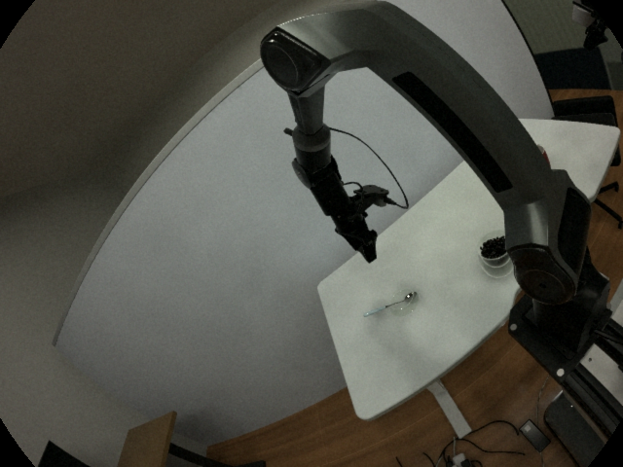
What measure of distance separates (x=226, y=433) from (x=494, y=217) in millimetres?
2143

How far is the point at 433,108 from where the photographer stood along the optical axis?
0.471ft

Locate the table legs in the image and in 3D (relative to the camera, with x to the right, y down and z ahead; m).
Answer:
[445,403], at (0.613, 0.779, 0.841)

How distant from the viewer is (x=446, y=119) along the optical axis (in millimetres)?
142

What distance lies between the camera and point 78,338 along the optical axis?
0.969 m

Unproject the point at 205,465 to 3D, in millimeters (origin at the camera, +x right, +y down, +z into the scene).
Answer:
(-691, 1518, 1019)

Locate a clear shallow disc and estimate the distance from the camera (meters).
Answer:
[402, 292], 0.642 meters

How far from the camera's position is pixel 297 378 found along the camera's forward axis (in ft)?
4.039

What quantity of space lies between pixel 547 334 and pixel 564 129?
0.894 m

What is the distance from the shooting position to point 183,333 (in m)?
1.031

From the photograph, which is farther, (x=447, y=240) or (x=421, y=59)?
(x=447, y=240)

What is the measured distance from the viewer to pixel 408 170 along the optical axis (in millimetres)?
916

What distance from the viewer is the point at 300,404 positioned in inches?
52.42

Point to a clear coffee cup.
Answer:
(498, 266)

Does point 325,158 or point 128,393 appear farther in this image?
point 128,393

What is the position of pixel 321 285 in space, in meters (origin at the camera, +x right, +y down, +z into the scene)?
(0.040, 0.202, 0.952)

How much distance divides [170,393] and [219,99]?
65.17 inches

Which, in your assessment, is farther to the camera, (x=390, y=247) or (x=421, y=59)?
(x=390, y=247)

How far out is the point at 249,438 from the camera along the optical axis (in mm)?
1369

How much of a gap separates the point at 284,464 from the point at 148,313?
3.934 feet
